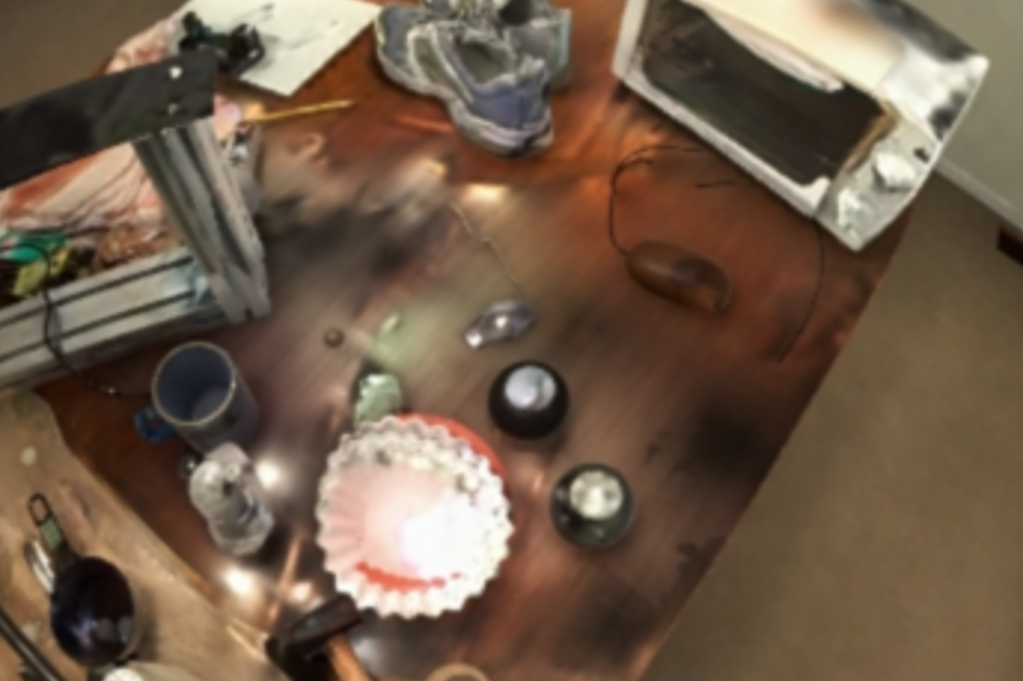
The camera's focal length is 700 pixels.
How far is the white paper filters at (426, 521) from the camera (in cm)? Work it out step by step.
Real size ≈ 15.1 cm
Edge pixels: (315, 509), (514, 531)
Apparent size = √((514 - 315)² + (531 - 509)²) = 200 px
Depth = focal length · real size / apparent size = 700 · 15.1 / 200 = 52.9 cm
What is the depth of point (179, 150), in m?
0.381
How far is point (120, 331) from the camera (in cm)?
52.8
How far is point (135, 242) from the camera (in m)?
0.545
